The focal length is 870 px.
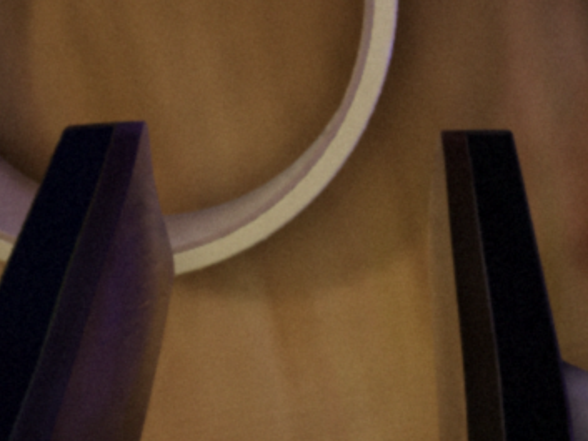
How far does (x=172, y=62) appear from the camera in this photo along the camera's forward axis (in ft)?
0.494

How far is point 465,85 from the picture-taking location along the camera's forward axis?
14.6 centimetres

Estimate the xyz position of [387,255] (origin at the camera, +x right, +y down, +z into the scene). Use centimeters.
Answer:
(1.7, 0.6, 15.5)

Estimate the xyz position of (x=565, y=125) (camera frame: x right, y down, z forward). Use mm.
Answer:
(47, -16, 146)

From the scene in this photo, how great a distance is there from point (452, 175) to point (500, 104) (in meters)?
0.075

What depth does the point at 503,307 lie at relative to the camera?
0.214 ft

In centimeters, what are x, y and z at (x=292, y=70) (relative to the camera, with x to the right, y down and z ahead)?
(0.0, -2.6, 14.9)

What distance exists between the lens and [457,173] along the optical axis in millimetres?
76

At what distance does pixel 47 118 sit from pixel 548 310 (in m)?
0.112

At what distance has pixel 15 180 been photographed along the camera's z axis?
15.4 cm

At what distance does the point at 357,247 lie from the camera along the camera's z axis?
0.509 ft

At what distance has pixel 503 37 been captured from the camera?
0.472ft

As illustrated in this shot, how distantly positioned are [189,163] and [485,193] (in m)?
0.088

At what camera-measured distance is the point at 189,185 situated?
15.6cm

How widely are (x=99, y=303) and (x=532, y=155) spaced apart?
9.8 centimetres

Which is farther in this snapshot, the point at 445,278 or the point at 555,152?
the point at 555,152

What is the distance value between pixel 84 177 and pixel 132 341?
15 millimetres

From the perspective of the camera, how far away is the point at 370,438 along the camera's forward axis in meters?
0.163
